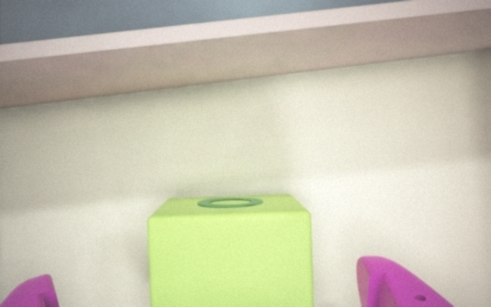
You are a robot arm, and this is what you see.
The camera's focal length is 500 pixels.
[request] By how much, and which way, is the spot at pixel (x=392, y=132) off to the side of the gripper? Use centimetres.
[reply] 3.0 centimetres right
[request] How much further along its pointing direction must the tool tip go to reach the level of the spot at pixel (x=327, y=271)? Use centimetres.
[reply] 2.6 centimetres
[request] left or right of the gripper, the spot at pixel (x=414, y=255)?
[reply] right
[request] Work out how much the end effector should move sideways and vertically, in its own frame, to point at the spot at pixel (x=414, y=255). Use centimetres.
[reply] 3.6 centimetres right; 1.9 centimetres down
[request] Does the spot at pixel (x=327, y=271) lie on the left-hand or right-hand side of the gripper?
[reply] right
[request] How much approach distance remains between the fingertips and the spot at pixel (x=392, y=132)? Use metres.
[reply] 0.040 metres
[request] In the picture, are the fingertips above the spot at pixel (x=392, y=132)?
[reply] no
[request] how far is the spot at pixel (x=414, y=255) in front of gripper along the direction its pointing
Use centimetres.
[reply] 2.8 centimetres
